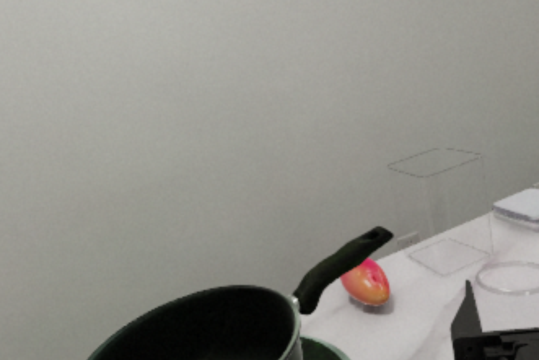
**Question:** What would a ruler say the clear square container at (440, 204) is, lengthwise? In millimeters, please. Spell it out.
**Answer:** two hundred fourteen millimetres

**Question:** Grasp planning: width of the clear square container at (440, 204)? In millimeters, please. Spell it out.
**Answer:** one hundred forty-five millimetres

